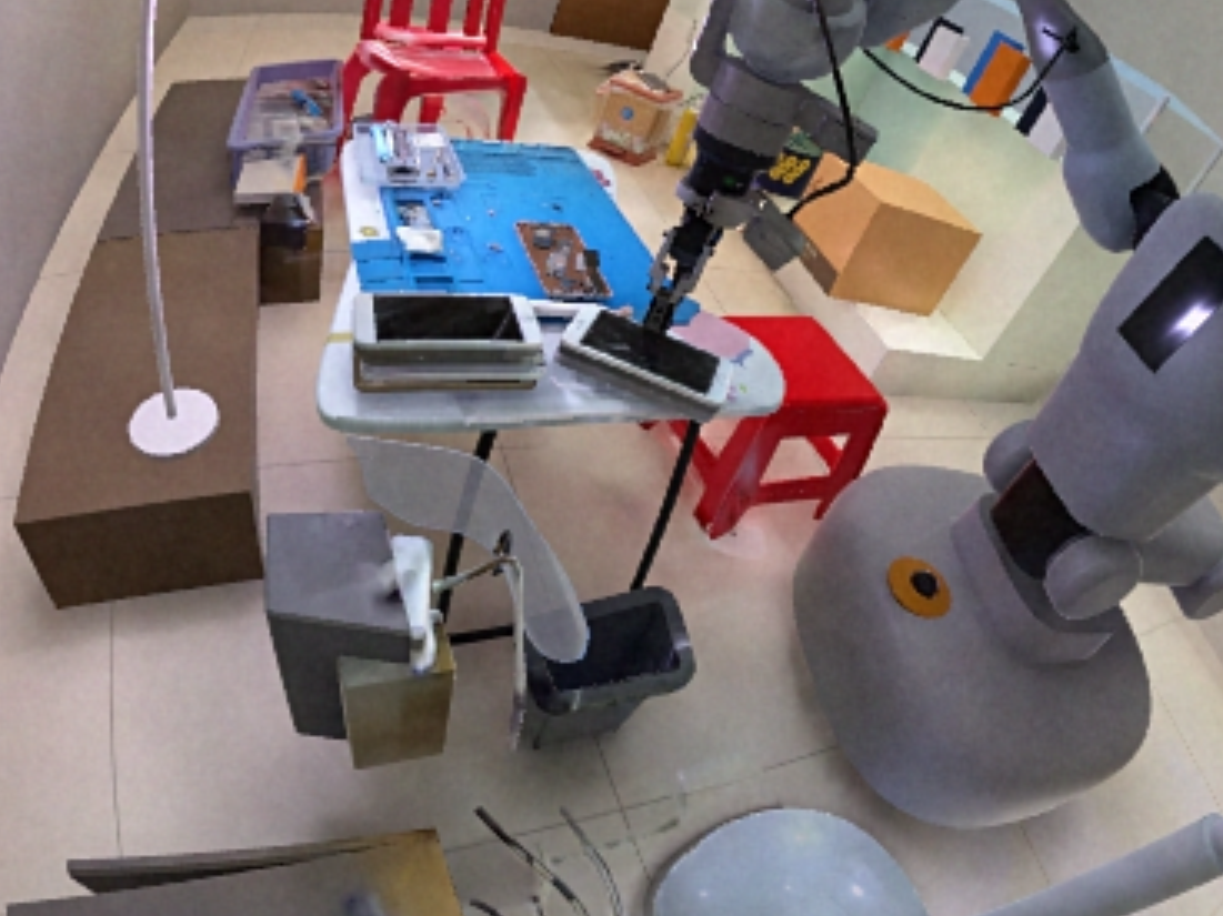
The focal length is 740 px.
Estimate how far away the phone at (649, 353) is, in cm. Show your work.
Physical size ≈ 15.4 cm
Opposite edges: (573, 322), (729, 386)
Apparent size = sqrt((729 - 573)^2 + (386 - 322)^2) = 169 px
Depth = focal length * physical size / apparent size = 740 * 15.4 / 169 = 67.4 cm
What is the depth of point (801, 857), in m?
0.867
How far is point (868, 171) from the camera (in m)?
1.510
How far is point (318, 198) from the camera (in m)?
1.130
